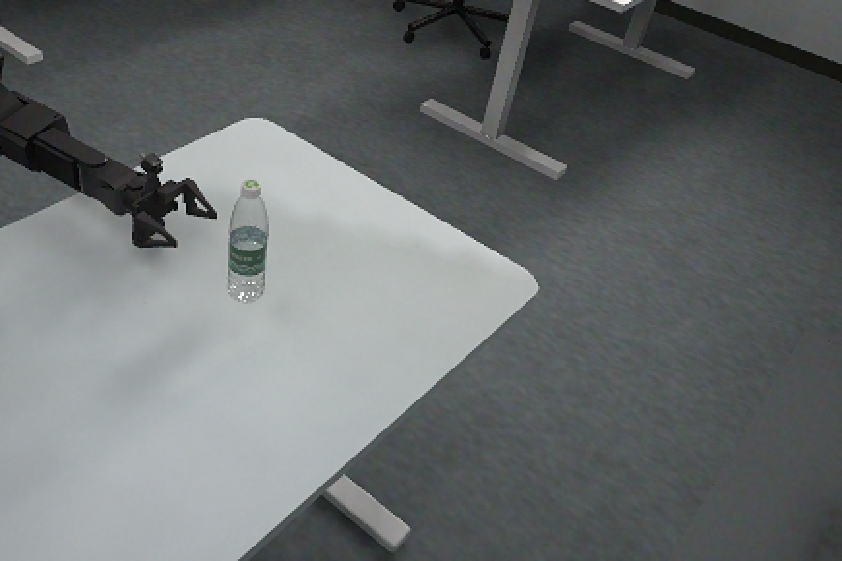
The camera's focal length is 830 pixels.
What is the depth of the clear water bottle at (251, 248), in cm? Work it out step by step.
Actual size ≈ 6.1 cm
Endpoints: (228, 248), (267, 248)
Apparent size = 267 − 228 = 39 px
Depth = focal length × actual size / apparent size = 830 × 6.1 / 39 = 129.8 cm
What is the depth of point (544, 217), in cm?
293.3
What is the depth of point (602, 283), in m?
2.68
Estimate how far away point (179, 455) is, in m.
1.15
